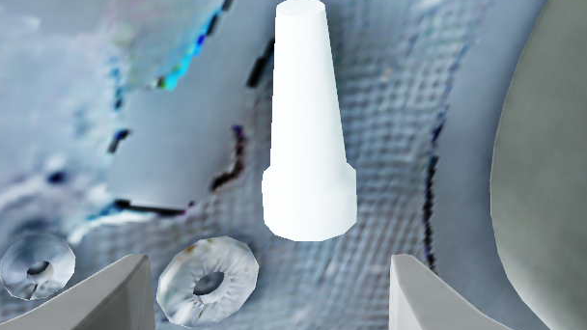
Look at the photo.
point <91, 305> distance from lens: 12.7 cm
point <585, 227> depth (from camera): 20.5 cm
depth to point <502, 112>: 22.2 cm
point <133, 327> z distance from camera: 14.4 cm
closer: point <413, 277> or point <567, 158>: point <413, 277>
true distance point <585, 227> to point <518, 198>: 2.0 cm
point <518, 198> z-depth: 22.2 cm
